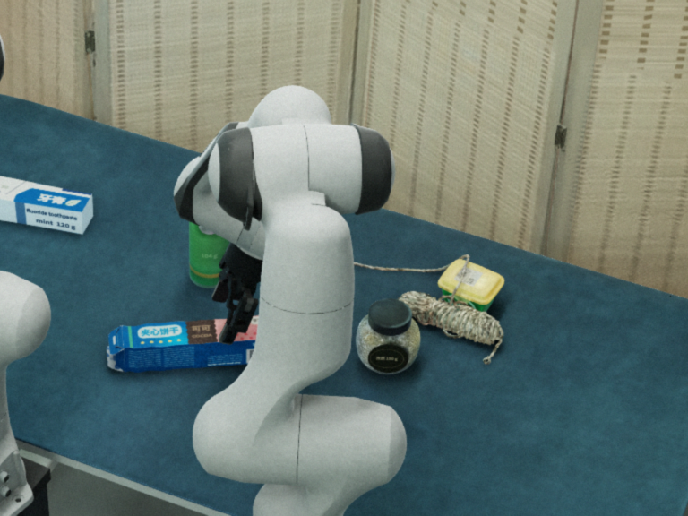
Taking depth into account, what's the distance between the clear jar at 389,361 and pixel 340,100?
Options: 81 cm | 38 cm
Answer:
81 cm
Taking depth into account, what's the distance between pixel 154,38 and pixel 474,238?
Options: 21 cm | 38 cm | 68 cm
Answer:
68 cm
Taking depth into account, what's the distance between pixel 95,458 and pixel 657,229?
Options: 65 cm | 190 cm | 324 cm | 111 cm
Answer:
111 cm
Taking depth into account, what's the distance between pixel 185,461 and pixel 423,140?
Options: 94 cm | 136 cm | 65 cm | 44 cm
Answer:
94 cm
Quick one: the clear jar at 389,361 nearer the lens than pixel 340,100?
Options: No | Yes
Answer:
Yes
